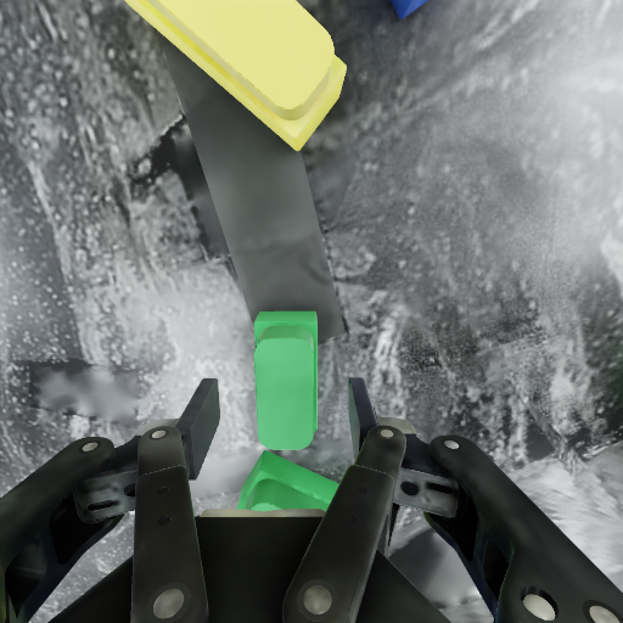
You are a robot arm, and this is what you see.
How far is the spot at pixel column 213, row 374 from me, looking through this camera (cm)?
21.1

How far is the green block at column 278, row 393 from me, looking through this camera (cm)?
17.3

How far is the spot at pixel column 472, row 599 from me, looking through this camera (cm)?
26.0

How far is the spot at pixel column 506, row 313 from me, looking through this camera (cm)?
20.1

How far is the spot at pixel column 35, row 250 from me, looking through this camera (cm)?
19.0

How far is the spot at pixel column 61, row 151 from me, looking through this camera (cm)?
17.7

